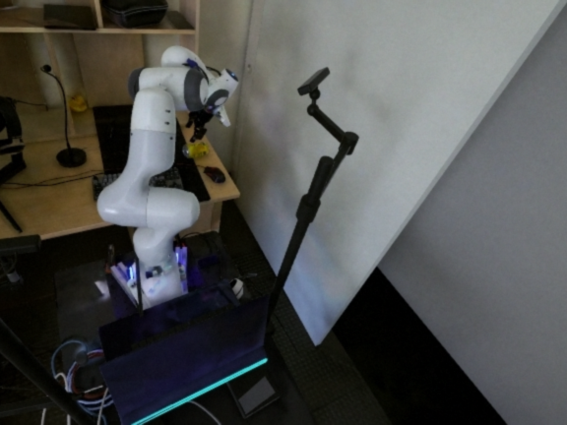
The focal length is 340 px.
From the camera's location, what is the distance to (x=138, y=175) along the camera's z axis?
2.611ft

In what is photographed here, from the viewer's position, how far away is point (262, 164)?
1998 millimetres

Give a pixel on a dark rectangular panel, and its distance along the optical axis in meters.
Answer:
[138, 377], 0.713 meters

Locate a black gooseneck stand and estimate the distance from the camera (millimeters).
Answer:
[73,160], 1409 millimeters

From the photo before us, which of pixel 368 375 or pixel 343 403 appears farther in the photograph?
pixel 368 375

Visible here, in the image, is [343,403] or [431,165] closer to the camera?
[431,165]

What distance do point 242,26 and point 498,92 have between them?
1472 mm

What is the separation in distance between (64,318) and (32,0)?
51.75 inches

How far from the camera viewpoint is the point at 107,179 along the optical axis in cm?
136.8

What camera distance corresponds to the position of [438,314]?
1.952 m

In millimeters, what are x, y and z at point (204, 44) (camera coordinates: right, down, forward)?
(-441, -927, 1828)

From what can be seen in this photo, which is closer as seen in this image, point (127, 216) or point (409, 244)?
point (127, 216)

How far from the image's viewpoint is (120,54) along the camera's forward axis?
1.604 m

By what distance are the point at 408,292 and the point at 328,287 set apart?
721 millimetres

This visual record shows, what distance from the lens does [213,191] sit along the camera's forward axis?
1496 millimetres

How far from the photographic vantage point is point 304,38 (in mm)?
1408

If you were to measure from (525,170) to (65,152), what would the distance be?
6.374 ft

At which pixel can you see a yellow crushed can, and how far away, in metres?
[190,153], 1.572 metres

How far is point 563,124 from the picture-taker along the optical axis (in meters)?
1.282

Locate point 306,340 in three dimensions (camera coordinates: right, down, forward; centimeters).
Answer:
(12.7, 72.9, 191.6)
